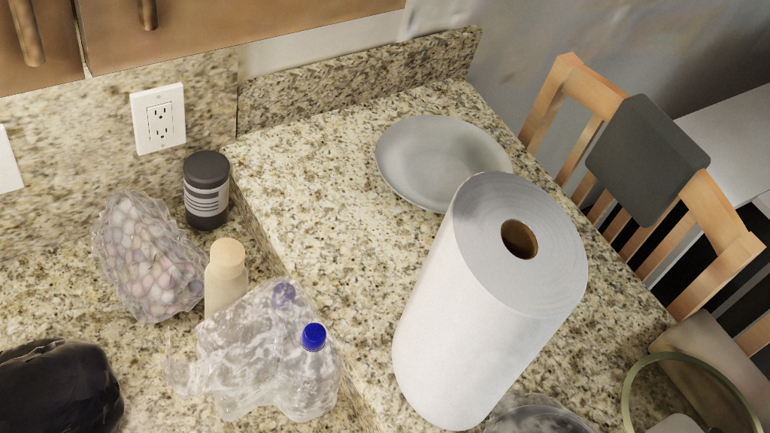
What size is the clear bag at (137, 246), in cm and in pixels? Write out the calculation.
Actual size ≈ 18.7 cm
Edges: (106, 207), (188, 311)
Size in the image = sqrt((188 - 106)^2 + (311 - 207)^2) = 132 px
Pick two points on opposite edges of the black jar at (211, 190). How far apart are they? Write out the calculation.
Actual size ≈ 6.5 cm
Edges: (184, 190), (228, 190)
Size in the image = 228 - 184 = 44 px
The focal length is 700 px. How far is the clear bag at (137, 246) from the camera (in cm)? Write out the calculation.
Distance = focal length * actual size / size in the image = 700 * 18.7 / 132 = 99.2 cm
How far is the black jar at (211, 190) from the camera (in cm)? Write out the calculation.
Distance = focal length * actual size / size in the image = 700 * 6.5 / 44 = 103.4 cm
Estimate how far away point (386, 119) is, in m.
1.191
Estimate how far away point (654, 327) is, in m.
1.036
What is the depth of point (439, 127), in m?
1.163
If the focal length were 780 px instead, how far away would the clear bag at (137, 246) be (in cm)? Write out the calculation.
Distance = focal length * actual size / size in the image = 780 * 18.7 / 132 = 110.5 cm
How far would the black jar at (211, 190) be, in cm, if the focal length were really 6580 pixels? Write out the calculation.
Distance = focal length * actual size / size in the image = 6580 * 6.5 / 44 = 972.0 cm
